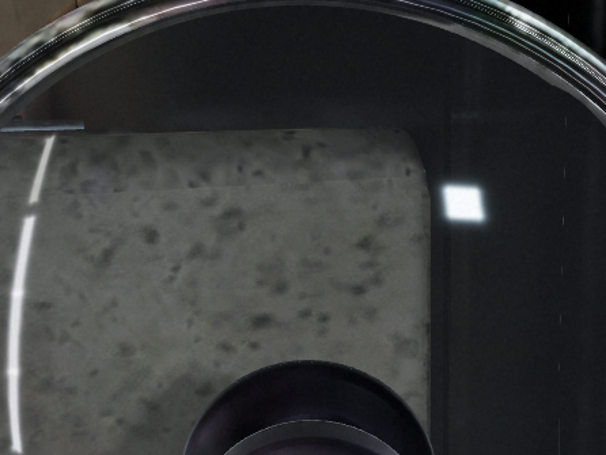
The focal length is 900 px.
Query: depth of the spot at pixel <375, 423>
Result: About 16.2 cm
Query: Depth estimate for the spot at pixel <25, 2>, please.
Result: About 100.1 cm
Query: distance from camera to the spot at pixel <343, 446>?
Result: About 13.8 cm
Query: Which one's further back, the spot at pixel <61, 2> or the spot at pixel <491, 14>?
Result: The spot at pixel <61, 2>
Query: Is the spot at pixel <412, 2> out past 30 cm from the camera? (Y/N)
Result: N
